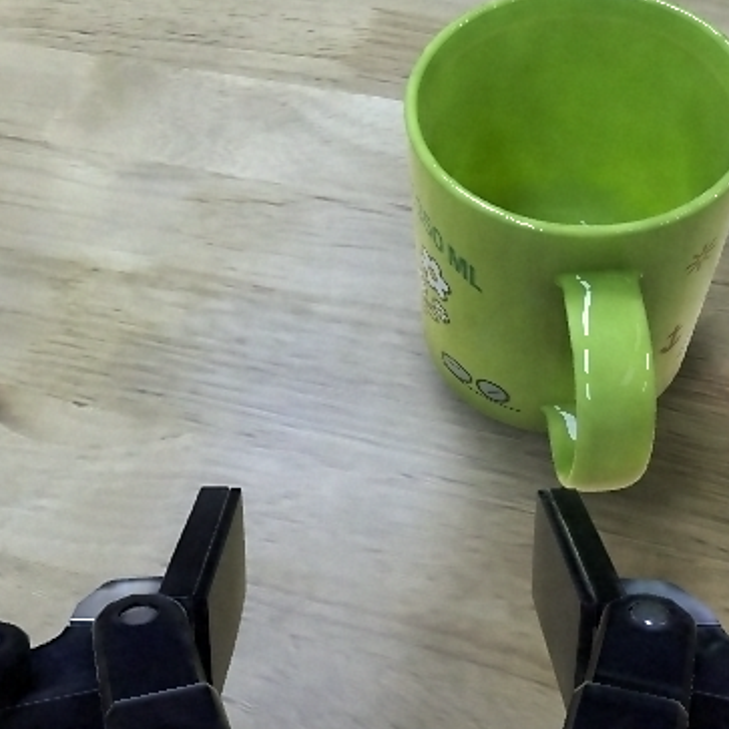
Please give distance of the spot at pixel [113, 615] from the green mug at [541, 177]. Use inches. Round it.
~9 inches

what depth is the green mug at [541, 177] at
Use inches. Round it.
Close to 12 inches.

How far away from the viewer does the spot at pixel [404, 244] sit? Use inches. Round it.
Its depth is about 13 inches.

In three-dimensional space, how far apart are the spot at pixel [137, 567] and the spot at pixel [404, 244]? Use inches. Round it.
Approximately 5 inches.

